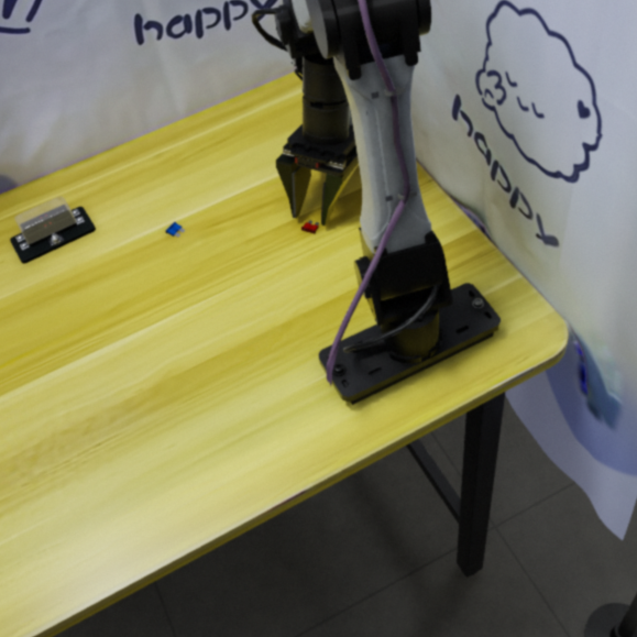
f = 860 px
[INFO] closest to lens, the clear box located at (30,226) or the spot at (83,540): The spot at (83,540)
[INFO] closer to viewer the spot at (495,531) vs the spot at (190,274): The spot at (190,274)
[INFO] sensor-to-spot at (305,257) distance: 106.2 cm
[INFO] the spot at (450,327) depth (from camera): 94.7 cm
